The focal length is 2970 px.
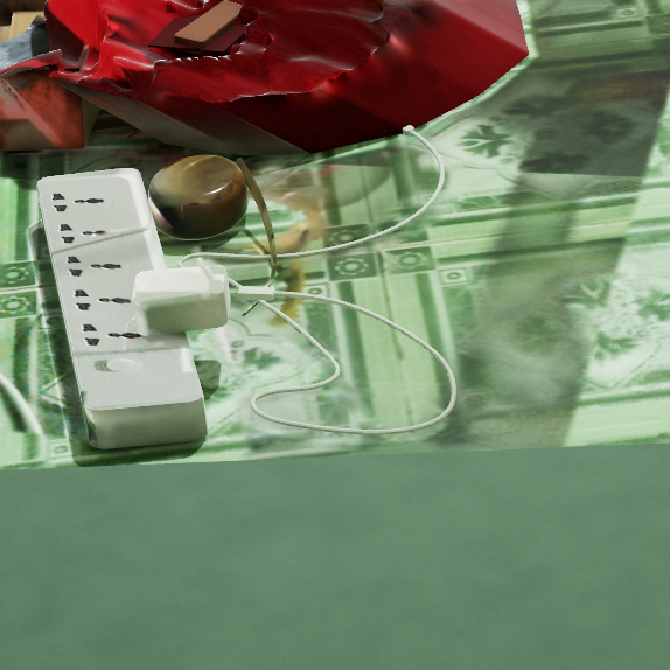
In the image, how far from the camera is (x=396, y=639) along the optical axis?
6.686 feet

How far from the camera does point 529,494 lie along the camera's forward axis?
216.7 centimetres

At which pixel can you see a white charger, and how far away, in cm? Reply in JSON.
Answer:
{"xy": [202, 301], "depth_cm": 231.4}

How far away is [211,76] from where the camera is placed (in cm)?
260.5

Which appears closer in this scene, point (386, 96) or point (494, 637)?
point (494, 637)

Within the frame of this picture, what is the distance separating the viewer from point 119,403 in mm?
2258

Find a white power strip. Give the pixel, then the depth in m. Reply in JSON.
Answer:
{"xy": [151, 399], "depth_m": 2.258}

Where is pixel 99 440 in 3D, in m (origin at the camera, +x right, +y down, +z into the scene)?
(-0.179, 0.080, 2.269)

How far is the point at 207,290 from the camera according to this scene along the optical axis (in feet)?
7.594

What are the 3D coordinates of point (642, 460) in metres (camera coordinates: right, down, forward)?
(0.227, 0.092, 2.190)

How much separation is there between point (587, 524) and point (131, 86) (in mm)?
698

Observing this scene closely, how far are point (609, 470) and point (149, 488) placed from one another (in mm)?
341

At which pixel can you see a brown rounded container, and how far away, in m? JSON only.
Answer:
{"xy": [193, 214], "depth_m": 2.507}

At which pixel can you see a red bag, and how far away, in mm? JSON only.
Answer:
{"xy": [328, 71], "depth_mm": 2630}

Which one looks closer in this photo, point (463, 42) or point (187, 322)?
point (187, 322)

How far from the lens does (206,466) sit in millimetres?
2234

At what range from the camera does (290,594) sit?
209.1 centimetres

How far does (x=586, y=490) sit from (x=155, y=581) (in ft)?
1.050

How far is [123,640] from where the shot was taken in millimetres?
2064

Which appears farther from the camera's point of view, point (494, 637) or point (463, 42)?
point (463, 42)

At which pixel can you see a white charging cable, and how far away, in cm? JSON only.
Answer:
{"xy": [259, 295], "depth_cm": 232.2}

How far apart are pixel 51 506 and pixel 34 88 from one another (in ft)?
1.875
